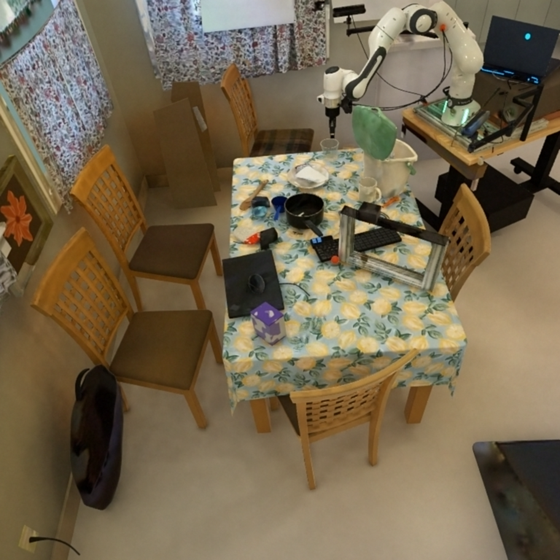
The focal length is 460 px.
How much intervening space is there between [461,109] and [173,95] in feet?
6.016

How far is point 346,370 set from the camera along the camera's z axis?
5.804 feet

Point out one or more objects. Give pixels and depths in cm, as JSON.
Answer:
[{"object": "chair", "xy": [183, 343], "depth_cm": 212.8}]

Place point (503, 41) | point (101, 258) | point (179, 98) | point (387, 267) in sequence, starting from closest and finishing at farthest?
1. point (387, 267)
2. point (101, 258)
3. point (503, 41)
4. point (179, 98)

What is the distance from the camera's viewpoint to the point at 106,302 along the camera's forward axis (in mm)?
2106

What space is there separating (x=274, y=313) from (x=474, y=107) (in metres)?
1.627

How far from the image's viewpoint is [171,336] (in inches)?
85.02

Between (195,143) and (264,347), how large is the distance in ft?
6.303

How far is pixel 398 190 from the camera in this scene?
2.260 meters

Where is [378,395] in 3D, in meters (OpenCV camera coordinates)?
(0.373, 0.439, 1.749)

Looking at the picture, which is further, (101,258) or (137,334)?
(137,334)

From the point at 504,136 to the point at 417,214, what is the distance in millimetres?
681

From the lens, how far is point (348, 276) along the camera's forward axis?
6.384 feet

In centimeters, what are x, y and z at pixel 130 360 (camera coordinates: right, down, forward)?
(-68.1, 36.6, 209.1)

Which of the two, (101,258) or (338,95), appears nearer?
(101,258)

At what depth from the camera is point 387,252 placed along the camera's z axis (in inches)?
79.74

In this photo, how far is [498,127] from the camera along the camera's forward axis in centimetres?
249.1

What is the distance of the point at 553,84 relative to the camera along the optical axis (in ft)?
7.635
